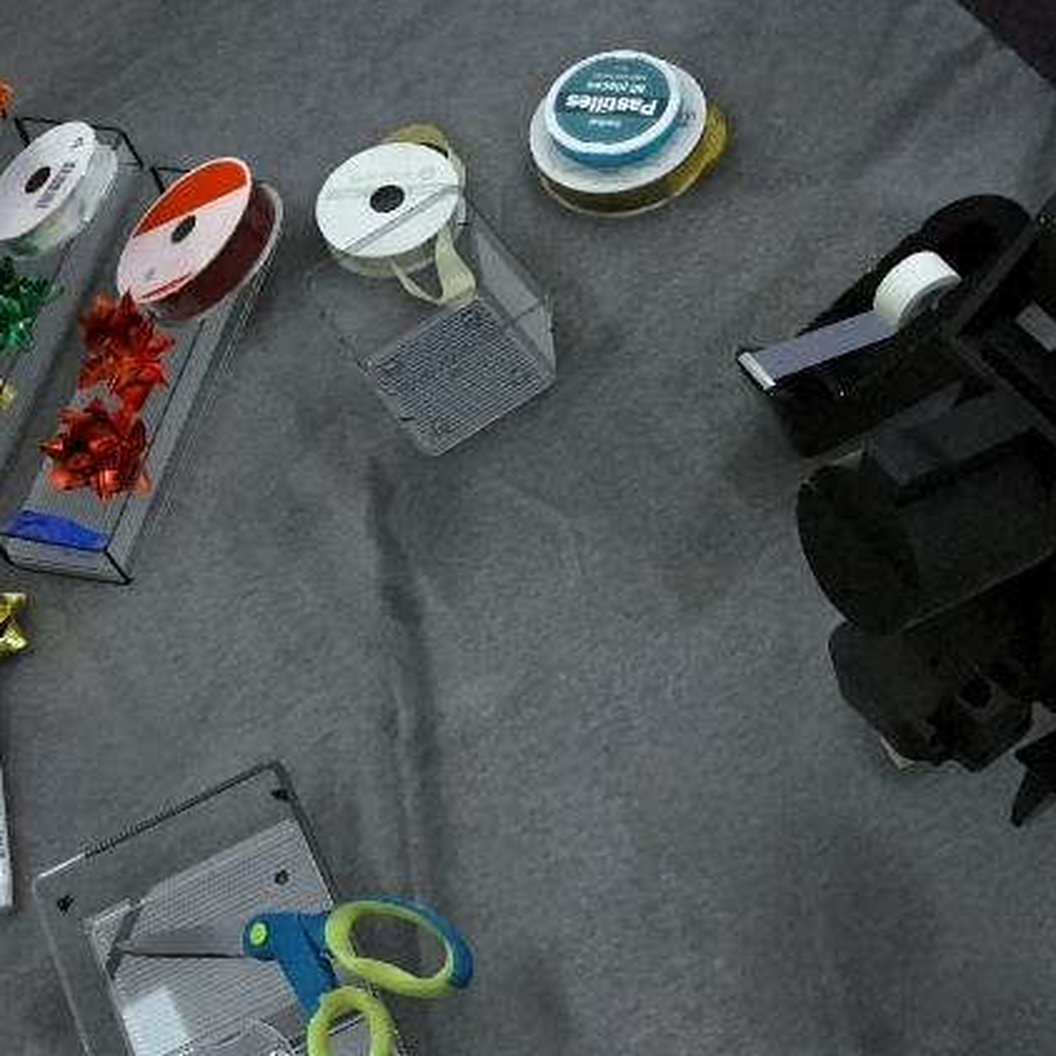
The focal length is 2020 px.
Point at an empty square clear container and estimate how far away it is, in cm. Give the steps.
Pixel: (416, 289)
Edges: (386, 222), (506, 412)
Span in the image = √((506 − 386)² + (412 − 222)²) = 225 px
Real span ≈ 11.6 cm
Depth = focal length × real span / span in the image = 2020 × 11.6 / 225 = 104.1 cm
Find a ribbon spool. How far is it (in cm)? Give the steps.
Pixel: (218, 208)
Edges: (146, 305), (255, 180)
Span in the image = √((255 − 146)² + (305 − 180)²) = 166 px
Real span ≈ 9.0 cm
Depth = focal length × real span / span in the image = 2020 × 9.0 / 166 = 109.5 cm
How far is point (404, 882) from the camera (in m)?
0.948
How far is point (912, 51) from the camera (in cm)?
113.8
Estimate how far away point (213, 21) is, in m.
1.268
